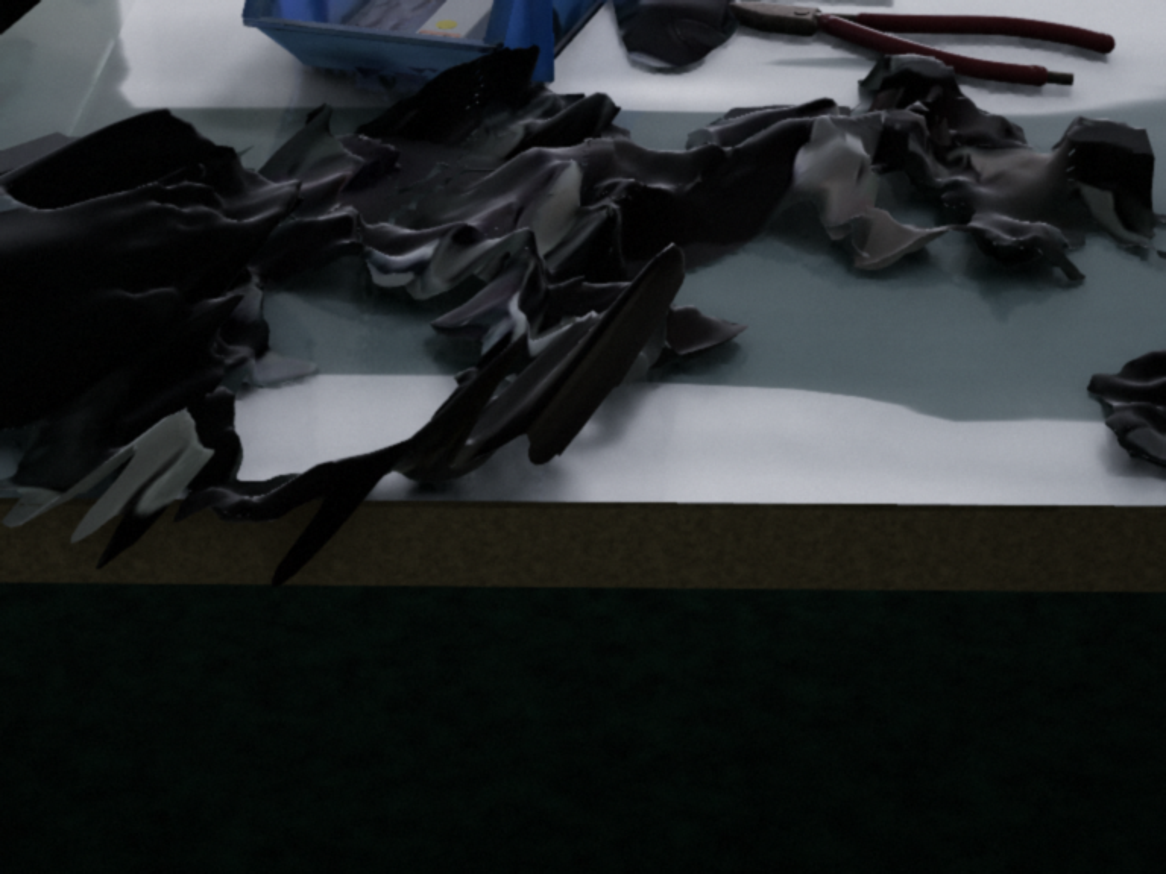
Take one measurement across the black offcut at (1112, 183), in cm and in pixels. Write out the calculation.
Physical span ≈ 3.1 cm
Endpoints: (1076, 202), (1153, 164)
Span in pixels = √((1153 - 1076)² + (202 - 164)²) = 86 px
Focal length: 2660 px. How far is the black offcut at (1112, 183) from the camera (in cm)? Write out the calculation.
Depth = focal length × physical span / span in pixels = 2660 × 3.1 / 86 = 95.9 cm
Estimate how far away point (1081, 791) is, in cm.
189.8
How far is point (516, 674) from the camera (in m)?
2.029
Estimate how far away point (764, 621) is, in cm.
208.1
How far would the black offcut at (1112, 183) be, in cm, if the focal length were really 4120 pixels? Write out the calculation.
Depth = focal length × physical span / span in pixels = 4120 × 3.1 / 86 = 148.5 cm
